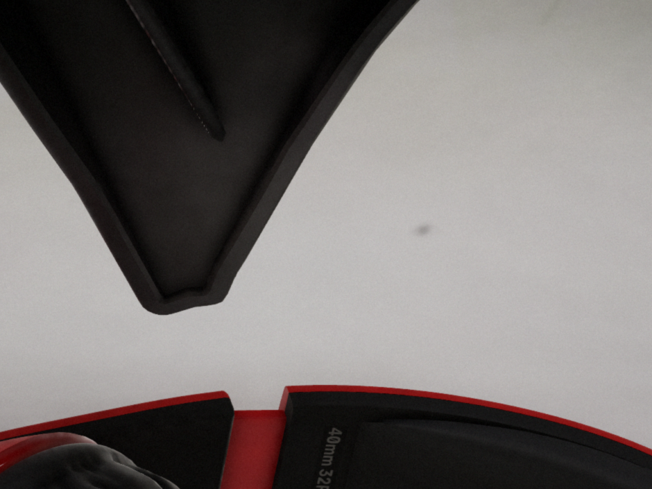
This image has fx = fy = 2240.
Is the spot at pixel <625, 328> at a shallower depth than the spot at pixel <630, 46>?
yes

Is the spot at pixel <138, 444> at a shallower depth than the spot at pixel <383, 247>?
yes

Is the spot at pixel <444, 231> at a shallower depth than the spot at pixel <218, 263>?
no

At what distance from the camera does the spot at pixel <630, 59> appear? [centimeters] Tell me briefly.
60.8 cm from the camera.

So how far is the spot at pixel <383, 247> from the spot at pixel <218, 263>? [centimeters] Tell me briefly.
Close to 18.2 cm.

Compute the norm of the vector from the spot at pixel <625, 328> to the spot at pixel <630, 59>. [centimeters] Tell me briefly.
I get 11.7 cm.

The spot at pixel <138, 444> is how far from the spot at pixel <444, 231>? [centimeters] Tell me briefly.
Close to 15.3 cm.

